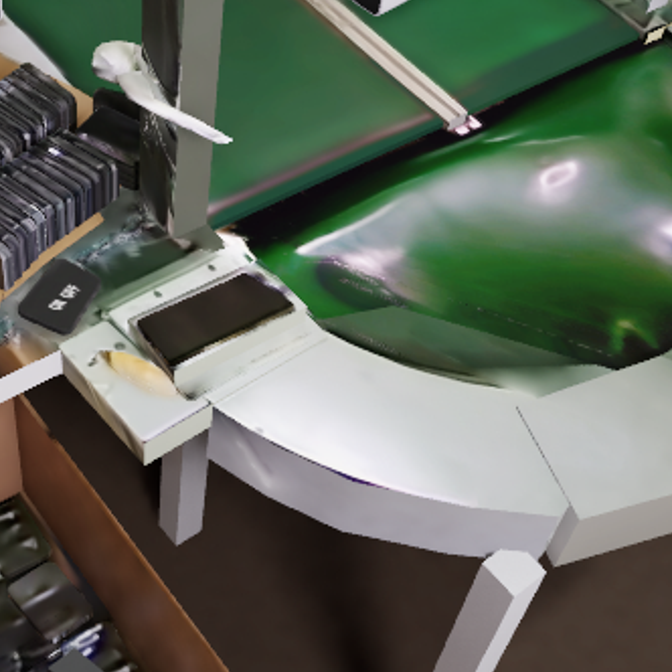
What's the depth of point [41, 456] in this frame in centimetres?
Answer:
approximately 138 centimeters
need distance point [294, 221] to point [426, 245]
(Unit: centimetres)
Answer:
approximately 16 centimeters
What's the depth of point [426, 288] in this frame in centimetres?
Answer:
approximately 145 centimeters
